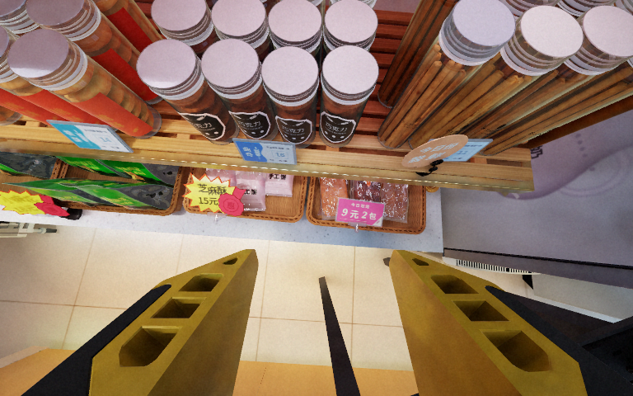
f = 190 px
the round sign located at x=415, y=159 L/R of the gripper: right
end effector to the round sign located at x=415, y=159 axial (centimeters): 22.3
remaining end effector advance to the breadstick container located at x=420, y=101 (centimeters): 19.6
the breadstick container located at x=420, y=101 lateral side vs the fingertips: right
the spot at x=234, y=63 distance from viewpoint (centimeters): 22.0
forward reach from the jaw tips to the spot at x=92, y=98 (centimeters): 21.9
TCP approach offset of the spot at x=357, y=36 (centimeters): 23.6
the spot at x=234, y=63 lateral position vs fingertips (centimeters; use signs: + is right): -9.7
